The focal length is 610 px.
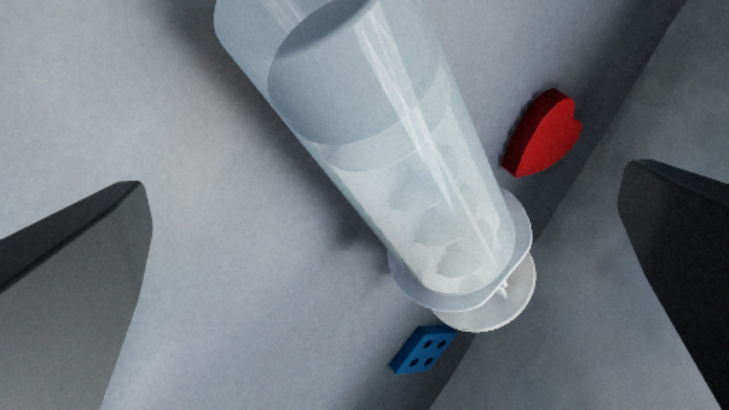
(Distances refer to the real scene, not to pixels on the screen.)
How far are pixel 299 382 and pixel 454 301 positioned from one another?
0.15 m

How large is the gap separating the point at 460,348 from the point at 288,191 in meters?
0.31

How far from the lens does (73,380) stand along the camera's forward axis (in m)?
0.08

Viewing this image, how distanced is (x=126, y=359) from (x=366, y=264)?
0.491 ft

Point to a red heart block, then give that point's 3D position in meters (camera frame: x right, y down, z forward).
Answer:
(546, 123), at (0.112, -0.051, 0.379)

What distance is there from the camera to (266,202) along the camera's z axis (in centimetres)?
30.4

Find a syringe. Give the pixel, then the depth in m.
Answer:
[477,264], 0.310 m

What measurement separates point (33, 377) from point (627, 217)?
9.7 cm

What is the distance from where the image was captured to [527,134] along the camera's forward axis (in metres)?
0.38

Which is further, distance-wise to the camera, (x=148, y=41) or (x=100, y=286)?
(x=148, y=41)

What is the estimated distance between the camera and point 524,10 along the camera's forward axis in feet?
1.07

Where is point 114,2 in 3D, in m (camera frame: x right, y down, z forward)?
(-0.084, -0.068, 0.206)

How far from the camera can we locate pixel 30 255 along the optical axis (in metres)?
0.08

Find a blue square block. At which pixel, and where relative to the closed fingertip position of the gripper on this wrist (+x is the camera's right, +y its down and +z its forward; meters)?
(425, 340), offset (0.043, 0.108, 0.368)

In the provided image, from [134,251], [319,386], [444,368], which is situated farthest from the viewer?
[444,368]

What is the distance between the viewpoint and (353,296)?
15.84 inches

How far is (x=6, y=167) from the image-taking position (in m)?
0.22

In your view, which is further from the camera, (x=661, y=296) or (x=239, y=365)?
(x=239, y=365)

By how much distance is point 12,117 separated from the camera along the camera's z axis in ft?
0.69

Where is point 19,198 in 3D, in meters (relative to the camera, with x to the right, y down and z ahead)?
(-0.129, -0.002, 0.229)
